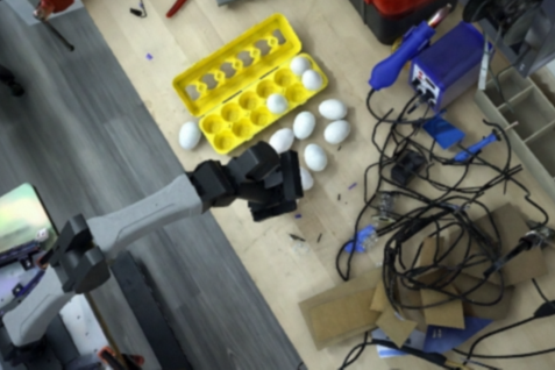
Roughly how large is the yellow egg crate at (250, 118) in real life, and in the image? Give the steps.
Real span ≈ 27.8 cm
Opposite edges: (197, 117), (301, 48)
Apparent span = √((301 - 197)² + (117 - 48)²) = 125 px
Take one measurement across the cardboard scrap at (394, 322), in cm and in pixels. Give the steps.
Real span ≈ 6.8 cm
Opposite edges: (382, 313), (409, 335)
Apparent span = √((409 - 382)² + (335 - 313)²) = 35 px
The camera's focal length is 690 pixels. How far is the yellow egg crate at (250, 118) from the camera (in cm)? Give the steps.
Depth = focal length × real span / apparent span = 690 × 27.8 / 125 = 153.5 cm
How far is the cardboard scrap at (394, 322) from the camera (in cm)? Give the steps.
Depth = focal length × real span / apparent span = 690 × 6.8 / 35 = 134.1 cm
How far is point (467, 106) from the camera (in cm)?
155.8
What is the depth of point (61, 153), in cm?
252.9
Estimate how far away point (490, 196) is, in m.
1.49
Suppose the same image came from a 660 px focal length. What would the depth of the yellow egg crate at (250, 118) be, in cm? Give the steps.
Depth = focal length × real span / apparent span = 660 × 27.8 / 125 = 146.8 cm
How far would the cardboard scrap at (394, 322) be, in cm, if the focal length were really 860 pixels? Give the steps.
Depth = focal length × real span / apparent span = 860 × 6.8 / 35 = 167.1 cm
